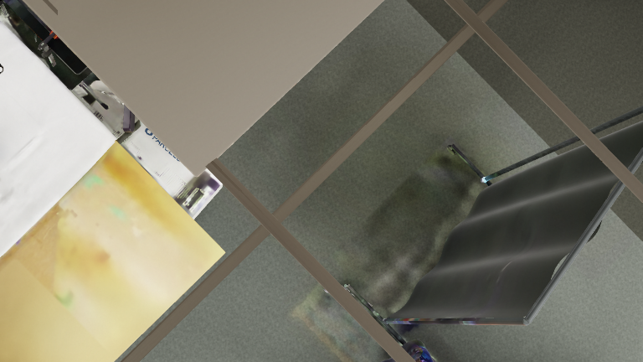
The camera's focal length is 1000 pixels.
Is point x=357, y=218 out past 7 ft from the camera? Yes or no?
Yes.
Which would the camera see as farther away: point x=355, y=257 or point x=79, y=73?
point x=355, y=257
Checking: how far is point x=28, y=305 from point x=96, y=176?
Estimated: 1.8 ft.
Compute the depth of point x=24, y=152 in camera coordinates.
Its depth is about 12.7 ft.
